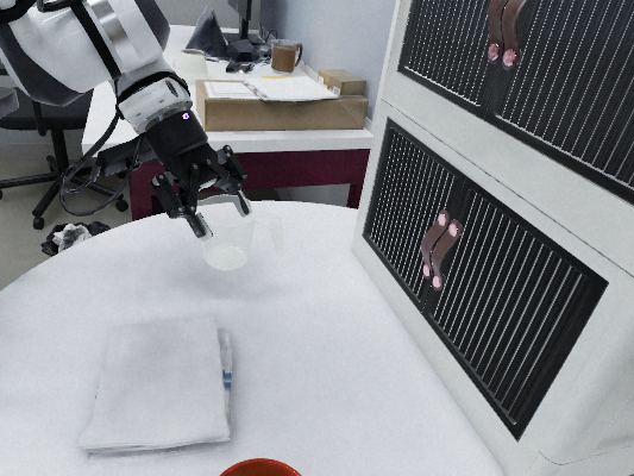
Give me the direct distance from the flat white rectangle at <274, 91> to the small carton at <345, 82>.
(1) 8.6 cm
(2) 20.4 cm
(3) 5.5 cm
(4) 13.2 cm
-> 2
Give me the direct distance from the brown mug at <280, 57> to the folded towel at <146, 390>.
(1) 92.1 cm
(2) 148.5 cm
-> 2
Give me the direct distance from pixel <283, 225> to the long carton at <353, 116>.
(1) 55.9 cm
(2) 20.6 cm
(3) 33.9 cm
-> 1
Give me the direct distance from the clear jug at <230, 249> to pixel <32, 380>.
(1) 11.0 cm
(2) 17.5 cm
(3) 27.8 cm
-> 3
Give me the direct distance from pixel <120, 210> to pixel <453, 232>.
(1) 57.5 cm
(2) 30.8 cm
(3) 201.4 cm
(4) 107.7 cm
-> 3
Give me the direct distance from pixel <62, 448> to pixel <19, 340>.
(1) 29.6 cm
(2) 17.6 cm
(3) 10.4 cm
(4) 6.2 cm
-> 2
Tell me the distance between the camera and the brown mug at <280, 57>.
(1) 174.5 cm
(2) 100.5 cm
-> 1
